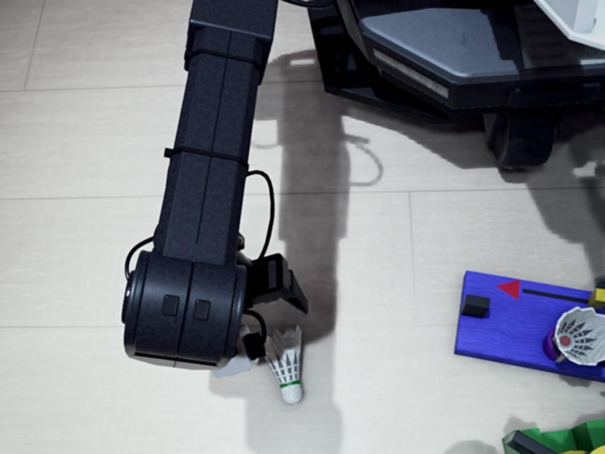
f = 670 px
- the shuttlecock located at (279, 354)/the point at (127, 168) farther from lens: the point at (127, 168)
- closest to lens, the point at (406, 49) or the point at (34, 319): the point at (406, 49)
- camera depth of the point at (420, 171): 97 cm
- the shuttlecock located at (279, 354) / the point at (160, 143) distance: 39 cm
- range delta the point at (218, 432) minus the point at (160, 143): -18 cm
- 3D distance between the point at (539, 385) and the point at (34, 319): 67 cm
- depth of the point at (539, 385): 83 cm
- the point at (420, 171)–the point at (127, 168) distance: 43 cm
